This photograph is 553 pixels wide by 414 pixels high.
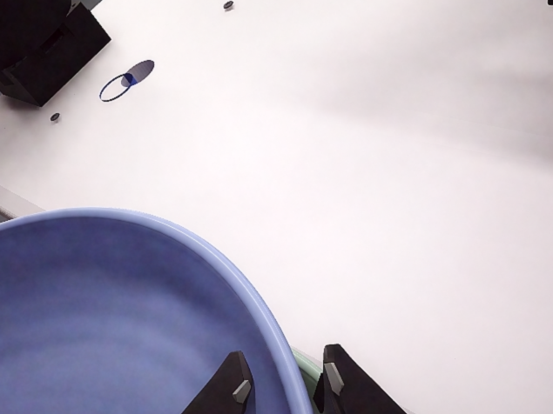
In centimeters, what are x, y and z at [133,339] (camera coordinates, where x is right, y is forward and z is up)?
(-3.1, 17.3, -2.9)

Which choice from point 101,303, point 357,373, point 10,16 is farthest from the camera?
point 10,16

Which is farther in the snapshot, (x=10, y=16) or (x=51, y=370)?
(x=10, y=16)

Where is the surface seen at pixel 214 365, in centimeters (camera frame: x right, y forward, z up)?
(-1.2, 15.3, -3.0)

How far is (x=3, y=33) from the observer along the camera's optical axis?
40.4 cm

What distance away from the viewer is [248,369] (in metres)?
0.120

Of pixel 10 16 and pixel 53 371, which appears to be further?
pixel 10 16

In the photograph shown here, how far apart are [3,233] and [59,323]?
0.025 metres

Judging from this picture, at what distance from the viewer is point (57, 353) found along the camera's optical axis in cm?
18.6

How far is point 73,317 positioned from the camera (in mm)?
187

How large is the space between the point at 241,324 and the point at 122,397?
0.041m

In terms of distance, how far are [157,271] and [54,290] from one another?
0.121ft

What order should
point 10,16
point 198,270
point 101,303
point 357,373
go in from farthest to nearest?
point 10,16 > point 101,303 > point 198,270 > point 357,373

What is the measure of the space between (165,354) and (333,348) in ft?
0.165

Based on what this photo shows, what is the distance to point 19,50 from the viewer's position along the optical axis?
41.1 cm

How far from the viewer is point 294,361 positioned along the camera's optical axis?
0.381ft

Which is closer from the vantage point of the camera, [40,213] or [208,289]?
[208,289]

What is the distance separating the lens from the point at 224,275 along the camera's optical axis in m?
0.136

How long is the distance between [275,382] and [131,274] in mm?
54

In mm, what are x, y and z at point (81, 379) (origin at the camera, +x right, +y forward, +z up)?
(-43, 178, -38)

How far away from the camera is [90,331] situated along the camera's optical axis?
18.3cm

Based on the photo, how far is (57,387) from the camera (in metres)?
0.181
